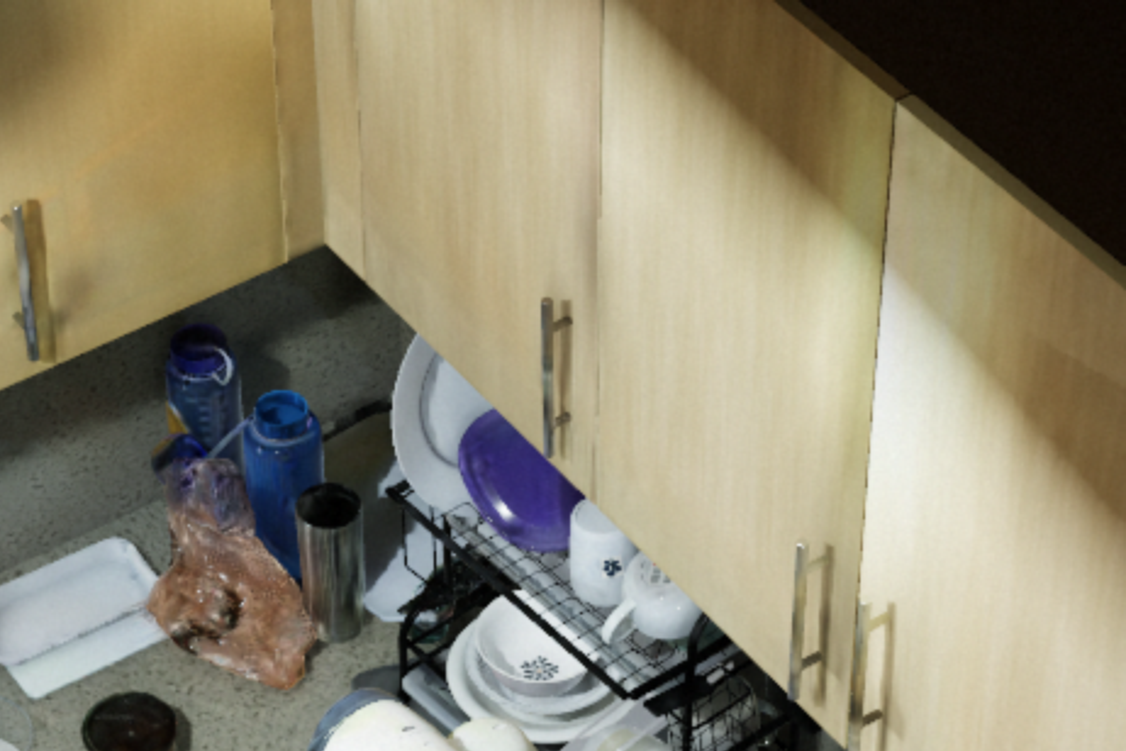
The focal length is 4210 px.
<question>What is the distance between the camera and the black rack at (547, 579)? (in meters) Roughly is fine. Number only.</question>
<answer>4.6</answer>
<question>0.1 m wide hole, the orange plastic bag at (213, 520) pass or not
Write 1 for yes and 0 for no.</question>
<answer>0</answer>
